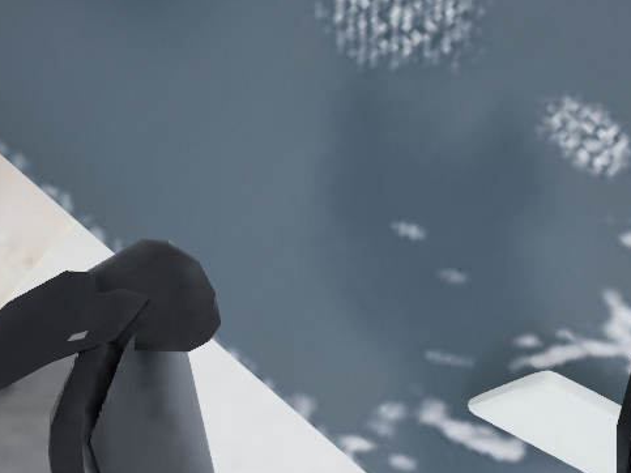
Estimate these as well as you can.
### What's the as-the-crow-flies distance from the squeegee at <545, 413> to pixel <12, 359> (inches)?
8.0 inches

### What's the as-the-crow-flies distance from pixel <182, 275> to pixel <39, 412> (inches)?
0.8 inches

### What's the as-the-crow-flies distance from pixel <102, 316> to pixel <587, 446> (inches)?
8.1 inches

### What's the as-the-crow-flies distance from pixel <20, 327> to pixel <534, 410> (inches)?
7.9 inches

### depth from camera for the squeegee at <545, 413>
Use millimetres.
275 millimetres

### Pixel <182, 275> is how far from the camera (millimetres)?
103 millimetres

